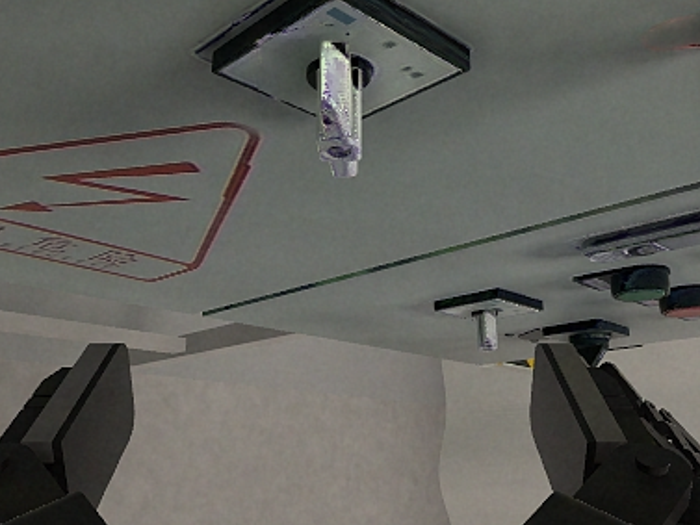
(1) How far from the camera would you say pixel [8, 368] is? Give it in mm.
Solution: It's 1411 millimetres away.
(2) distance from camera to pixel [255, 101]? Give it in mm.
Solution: 235 millimetres, roughly.
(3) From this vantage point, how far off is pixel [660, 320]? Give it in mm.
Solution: Roughly 556 millimetres from the viewpoint.
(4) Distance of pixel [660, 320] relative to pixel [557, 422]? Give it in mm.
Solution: Roughly 452 millimetres.
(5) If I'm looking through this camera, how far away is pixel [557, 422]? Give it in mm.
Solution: It's roughly 144 millimetres from the lens.
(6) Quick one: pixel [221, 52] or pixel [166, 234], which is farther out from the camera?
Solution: Probably pixel [166, 234].
